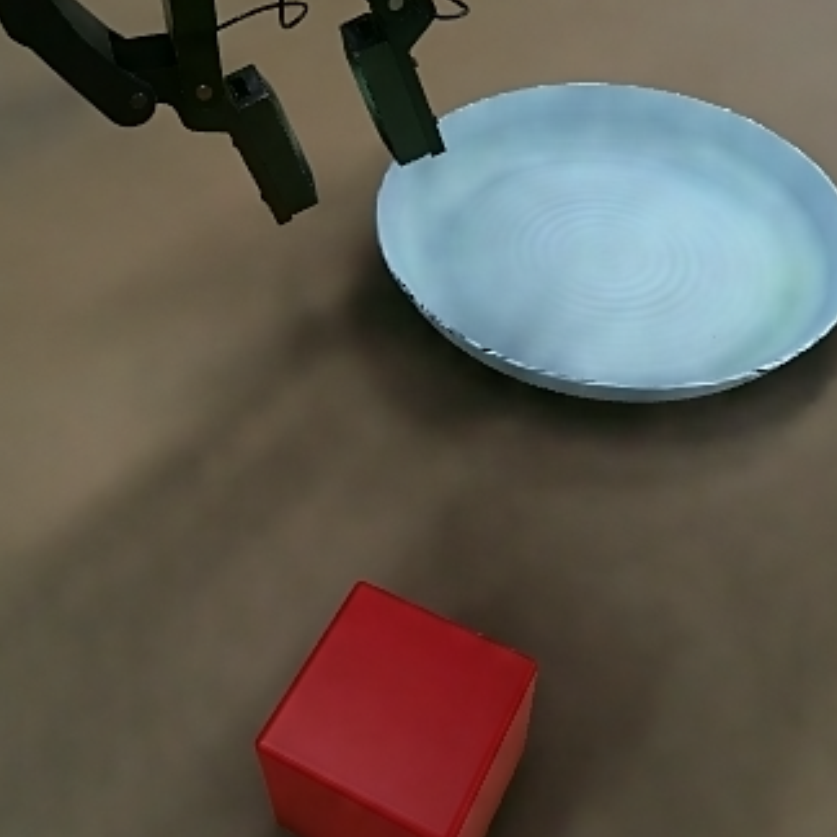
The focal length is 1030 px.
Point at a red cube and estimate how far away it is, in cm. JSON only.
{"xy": [401, 776], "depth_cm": 22.6}
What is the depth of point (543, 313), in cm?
39.4
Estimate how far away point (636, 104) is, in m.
0.466
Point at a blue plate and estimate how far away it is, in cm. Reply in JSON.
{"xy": [665, 233], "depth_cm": 42.8}
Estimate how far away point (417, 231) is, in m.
0.424
